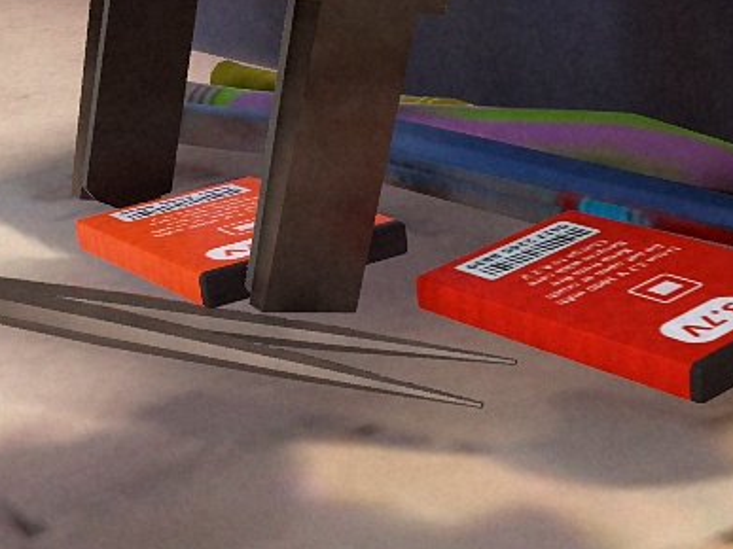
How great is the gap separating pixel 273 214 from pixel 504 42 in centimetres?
9.2

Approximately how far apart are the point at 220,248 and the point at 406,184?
4.5 cm

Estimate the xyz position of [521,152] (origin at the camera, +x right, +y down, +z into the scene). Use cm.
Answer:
(2.5, -2.0, 27.5)

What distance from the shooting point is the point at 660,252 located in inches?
9.45

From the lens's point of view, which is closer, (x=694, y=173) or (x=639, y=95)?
(x=694, y=173)

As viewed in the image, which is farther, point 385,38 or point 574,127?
point 574,127

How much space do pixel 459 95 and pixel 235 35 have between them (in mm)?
75

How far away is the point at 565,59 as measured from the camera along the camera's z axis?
0.963ft

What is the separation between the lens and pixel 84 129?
0.925 feet

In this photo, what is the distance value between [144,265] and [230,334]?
25 millimetres

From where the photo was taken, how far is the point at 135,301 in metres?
0.24

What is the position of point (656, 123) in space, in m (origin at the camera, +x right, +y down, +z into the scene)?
(0.046, -0.024, 0.269)

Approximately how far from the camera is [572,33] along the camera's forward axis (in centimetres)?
28.9

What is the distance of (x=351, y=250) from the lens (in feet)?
0.77

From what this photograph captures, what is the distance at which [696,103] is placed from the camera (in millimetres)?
283

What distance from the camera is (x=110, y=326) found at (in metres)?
0.24

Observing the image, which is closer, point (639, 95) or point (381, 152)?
point (381, 152)
